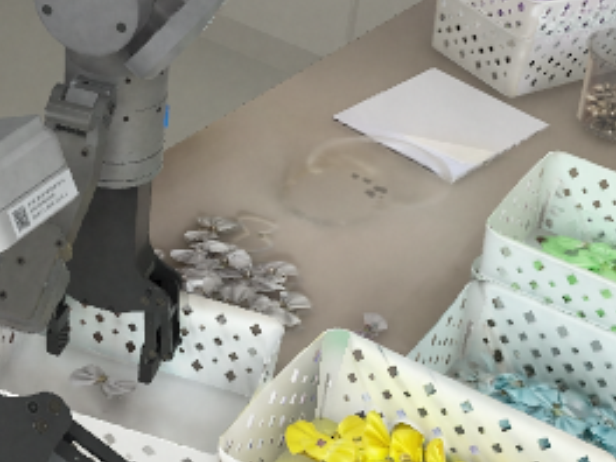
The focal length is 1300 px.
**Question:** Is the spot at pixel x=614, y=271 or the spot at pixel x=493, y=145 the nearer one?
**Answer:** spot at pixel x=614, y=271

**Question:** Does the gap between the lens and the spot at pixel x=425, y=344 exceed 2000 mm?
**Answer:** nope

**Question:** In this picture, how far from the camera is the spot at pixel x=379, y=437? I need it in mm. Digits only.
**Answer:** 753

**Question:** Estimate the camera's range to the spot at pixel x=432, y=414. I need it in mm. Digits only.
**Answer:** 748

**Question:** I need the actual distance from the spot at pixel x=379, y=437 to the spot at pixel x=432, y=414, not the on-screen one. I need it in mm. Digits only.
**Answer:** 34

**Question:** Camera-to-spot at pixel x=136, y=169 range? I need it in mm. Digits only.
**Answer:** 714

